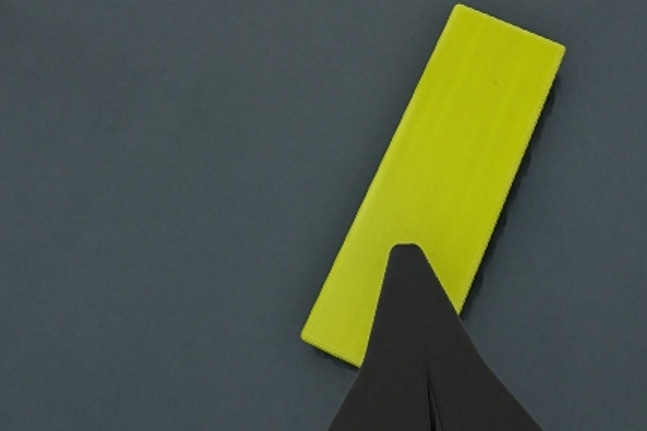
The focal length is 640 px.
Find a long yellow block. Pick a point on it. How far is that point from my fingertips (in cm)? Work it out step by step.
Where the fingertips would meet: at (403, 265), depth ≈ 11.7 cm
Long yellow block: at (475, 93), depth ≈ 15.6 cm
Forward = object depth − fingertip depth = 15.6 − 11.7 = 3.9 cm
Right of the fingertips ≈ 2.0 cm
Down from the fingertips ≈ -3.6 cm
Straight-line distance = √(forward² + right² + down²) = √(3.9² + 2.0² + (-3.6)²) = 5.7 cm
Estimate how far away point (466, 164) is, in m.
0.15
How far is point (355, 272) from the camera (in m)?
0.14
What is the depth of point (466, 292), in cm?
14.3
